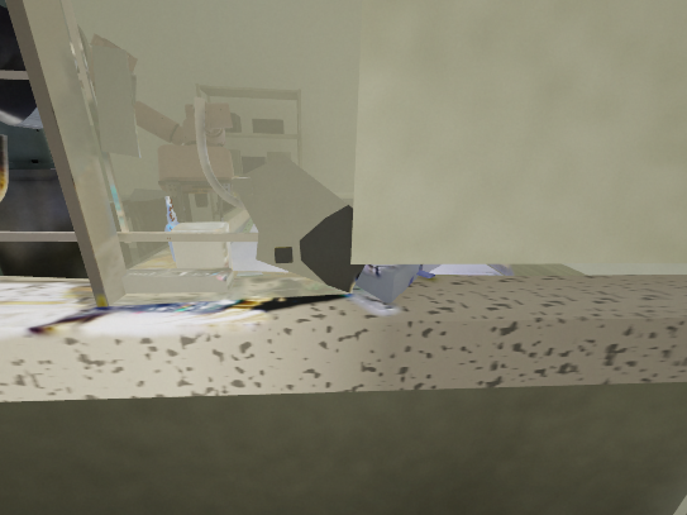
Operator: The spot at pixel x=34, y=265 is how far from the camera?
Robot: Approximately 0.544 m.
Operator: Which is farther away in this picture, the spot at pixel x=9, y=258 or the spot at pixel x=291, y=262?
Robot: The spot at pixel x=9, y=258.
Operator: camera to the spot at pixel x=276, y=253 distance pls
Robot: Approximately 0.367 m.
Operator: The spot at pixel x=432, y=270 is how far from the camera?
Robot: Approximately 0.514 m.
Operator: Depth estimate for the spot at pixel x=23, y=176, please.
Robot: Approximately 0.495 m.
